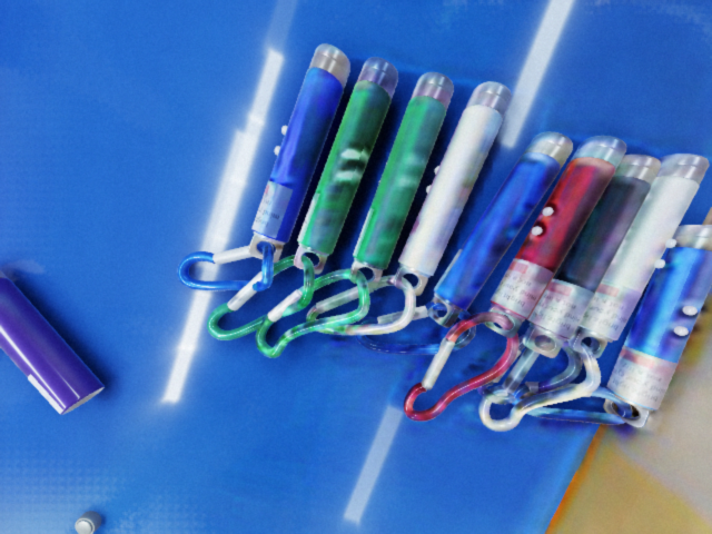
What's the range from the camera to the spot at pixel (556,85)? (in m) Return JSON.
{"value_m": 0.088}
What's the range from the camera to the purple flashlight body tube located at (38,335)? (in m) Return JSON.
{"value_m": 0.093}
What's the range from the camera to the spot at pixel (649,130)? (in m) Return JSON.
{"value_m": 0.089}
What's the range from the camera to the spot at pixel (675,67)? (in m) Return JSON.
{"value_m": 0.087}
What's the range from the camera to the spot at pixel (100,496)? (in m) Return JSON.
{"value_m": 0.108}
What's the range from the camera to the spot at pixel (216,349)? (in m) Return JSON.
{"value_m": 0.101}
